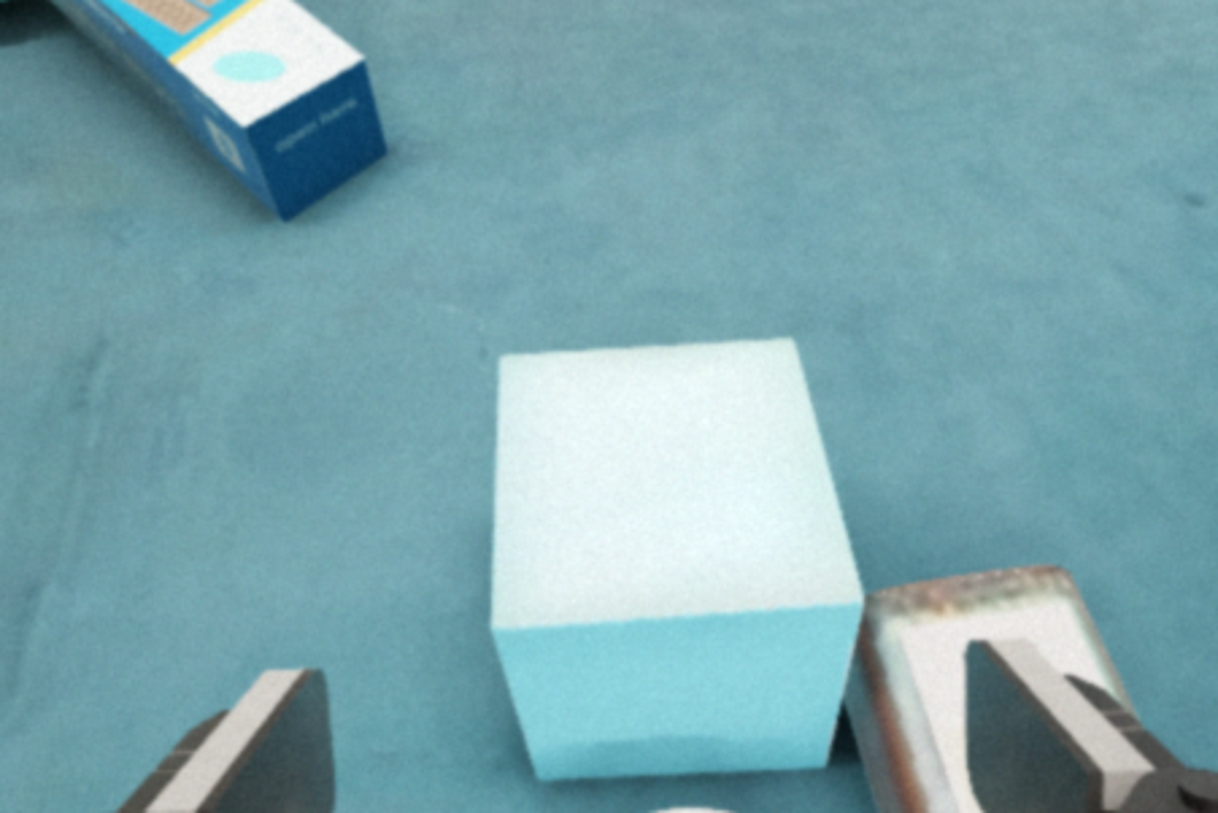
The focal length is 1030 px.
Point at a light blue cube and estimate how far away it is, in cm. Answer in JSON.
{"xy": [627, 506], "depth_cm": 20.7}
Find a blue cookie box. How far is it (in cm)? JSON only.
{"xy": [176, 44], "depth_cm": 35.0}
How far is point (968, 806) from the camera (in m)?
0.197
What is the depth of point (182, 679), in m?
0.261
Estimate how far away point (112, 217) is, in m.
0.372
